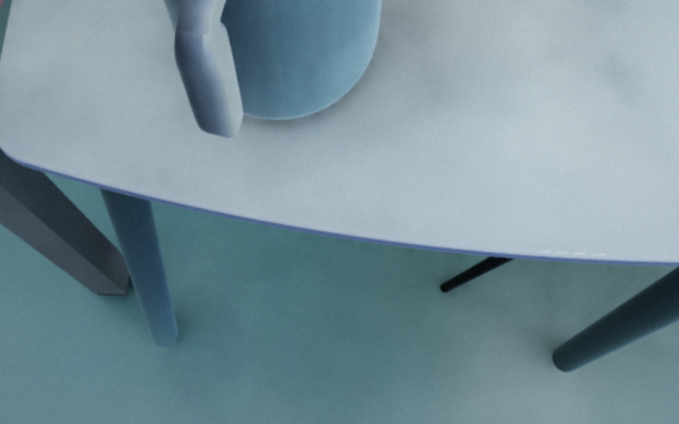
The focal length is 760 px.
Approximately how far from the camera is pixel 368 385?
1.198 meters

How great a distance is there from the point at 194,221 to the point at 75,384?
31.5 centimetres

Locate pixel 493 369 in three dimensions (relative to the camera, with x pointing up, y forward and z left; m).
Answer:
(-0.243, 1.208, -0.238)

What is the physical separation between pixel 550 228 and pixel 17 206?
567mm

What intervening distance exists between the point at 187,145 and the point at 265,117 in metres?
0.058

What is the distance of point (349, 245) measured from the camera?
126.7 centimetres

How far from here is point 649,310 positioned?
2.702 feet

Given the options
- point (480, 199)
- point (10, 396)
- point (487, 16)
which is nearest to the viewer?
point (480, 199)

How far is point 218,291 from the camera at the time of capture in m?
1.241

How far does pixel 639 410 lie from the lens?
3.910 ft

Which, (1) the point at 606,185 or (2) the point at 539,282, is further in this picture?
(2) the point at 539,282

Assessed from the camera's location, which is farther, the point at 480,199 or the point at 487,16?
the point at 487,16

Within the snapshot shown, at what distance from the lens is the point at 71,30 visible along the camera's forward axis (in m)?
0.544

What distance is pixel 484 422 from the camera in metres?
1.184

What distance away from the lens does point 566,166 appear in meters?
0.516

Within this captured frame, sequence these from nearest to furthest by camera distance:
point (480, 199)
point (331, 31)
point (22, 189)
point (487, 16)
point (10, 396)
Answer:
point (331, 31)
point (480, 199)
point (487, 16)
point (22, 189)
point (10, 396)

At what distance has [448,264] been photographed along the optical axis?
1259mm

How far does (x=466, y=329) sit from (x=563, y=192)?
745mm

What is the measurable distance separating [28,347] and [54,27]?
0.804 metres

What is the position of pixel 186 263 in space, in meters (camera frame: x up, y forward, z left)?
(-0.084, 1.255, 0.252)

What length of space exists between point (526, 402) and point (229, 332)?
472 millimetres

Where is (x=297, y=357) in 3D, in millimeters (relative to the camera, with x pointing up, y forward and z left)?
(-228, 1210, 67)

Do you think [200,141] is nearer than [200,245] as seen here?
Yes
